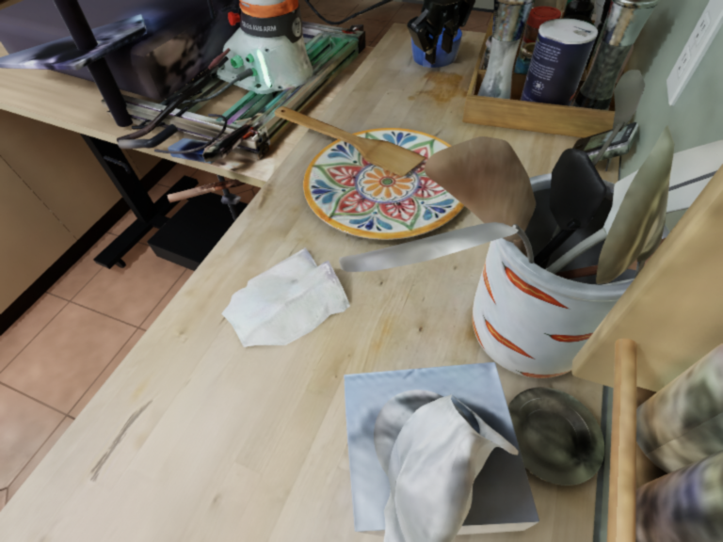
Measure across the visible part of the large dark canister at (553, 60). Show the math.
Actual size ≈ 8.5 cm
Opposite edges: (531, 55), (584, 69)
Size in pixels = √((584 - 531)² + (69 - 55)²) = 55 px
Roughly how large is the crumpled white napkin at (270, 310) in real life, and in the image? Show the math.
Actual size ≈ 14.3 cm
Opposite edges: (235, 331), (335, 273)
Size in pixels = √((335 - 235)² + (331 - 273)²) = 116 px
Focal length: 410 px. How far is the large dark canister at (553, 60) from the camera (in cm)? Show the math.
Distance from the camera = focal length × actual size / size in pixels = 410 × 8.5 / 55 = 63.4 cm
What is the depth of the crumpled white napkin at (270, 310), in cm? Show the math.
Distance from the camera = focal length × actual size / size in pixels = 410 × 14.3 / 116 = 50.5 cm
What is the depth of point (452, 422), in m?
0.234
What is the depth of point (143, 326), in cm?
161.9
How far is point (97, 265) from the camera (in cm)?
182.6
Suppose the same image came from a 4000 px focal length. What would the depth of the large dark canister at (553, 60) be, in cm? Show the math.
Distance from the camera = focal length × actual size / size in pixels = 4000 × 8.5 / 55 = 618.2 cm
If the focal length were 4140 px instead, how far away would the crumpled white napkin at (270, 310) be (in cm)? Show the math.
Distance from the camera = focal length × actual size / size in pixels = 4140 × 14.3 / 116 = 510.4 cm
